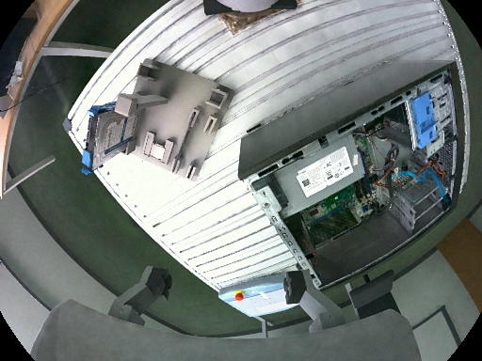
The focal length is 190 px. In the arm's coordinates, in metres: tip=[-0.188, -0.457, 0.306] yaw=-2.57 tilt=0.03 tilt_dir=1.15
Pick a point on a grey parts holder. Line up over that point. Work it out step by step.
Grey parts holder: pixel (161, 100)
Going straight down, the gripper lands at: (239, 144)
Gap right in the picture ≈ -0.143 m
Gap up in the picture ≈ 0.101 m
Picture right, in the arm's axes = (cos(yaw), sin(yaw)) = (cos(-2.57), sin(-2.57)) = (-0.841, -0.541)
Picture up, in the arm's axes = (-sin(yaw), cos(yaw)) = (0.541, -0.841)
Move = gap right * picture right + gap up * picture up = -0.143 * (-0.841, -0.541) + 0.101 * (0.541, -0.841) = (0.175, -0.008) m
Goal = tip + move = (-0.188, -0.457) + (0.175, -0.008) = (-0.013, -0.465) m
Distance to move = sqrt(0.175^2 + (-0.008)^2) = 0.175 m
Already lined up (within 0.02 m)? 0.175 >= 0.02, so no
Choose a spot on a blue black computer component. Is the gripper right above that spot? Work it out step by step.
Blue black computer component: pixel (115, 125)
Going straight down, the gripper lands at: (239, 144)
Gap right in the picture ≈ -0.211 m
Gap up in the picture ≈ 0.071 m
Picture right, in the arm's axes = (cos(yaw), sin(yaw)) = (cos(-2.57), sin(-2.57)) = (-0.841, -0.541)
Picture up, in the arm's axes = (-sin(yaw), cos(yaw)) = (0.541, -0.841)
Move = gap right * picture right + gap up * picture up = -0.211 * (-0.841, -0.541) + 0.071 * (0.541, -0.841) = (0.216, 0.054) m
Goal = tip + move = (-0.188, -0.457) + (0.216, 0.054) = (0.028, -0.403) m
Distance to move = sqrt(0.216^2 + 0.054^2) = 0.223 m
Lined up (within 0.02 m)? 0.223 >= 0.02, so no
